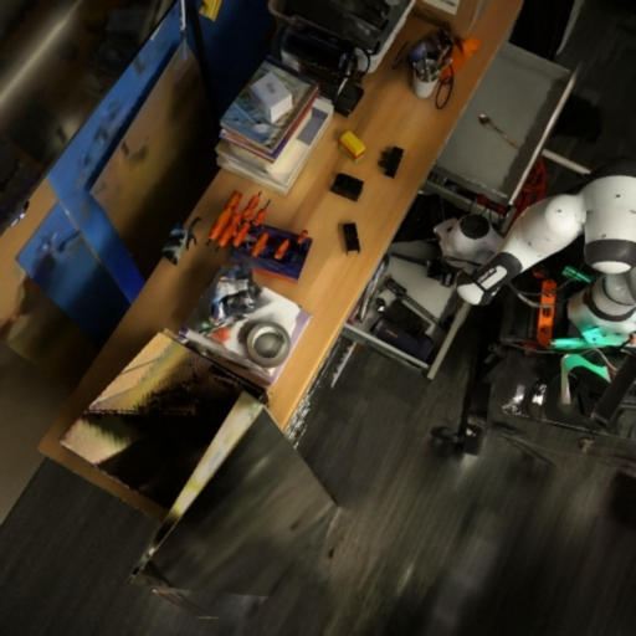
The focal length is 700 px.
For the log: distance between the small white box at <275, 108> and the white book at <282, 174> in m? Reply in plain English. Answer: My estimate is 0.19 m.
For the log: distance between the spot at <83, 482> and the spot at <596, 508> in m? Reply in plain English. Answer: My estimate is 1.90 m.
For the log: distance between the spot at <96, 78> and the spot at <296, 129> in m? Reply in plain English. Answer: My estimate is 0.59 m.
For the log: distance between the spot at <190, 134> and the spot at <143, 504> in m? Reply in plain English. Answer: My estimate is 1.22 m.
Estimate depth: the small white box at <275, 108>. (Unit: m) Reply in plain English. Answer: It's about 1.75 m away.
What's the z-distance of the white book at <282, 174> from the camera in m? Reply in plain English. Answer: Maybe 1.88 m.
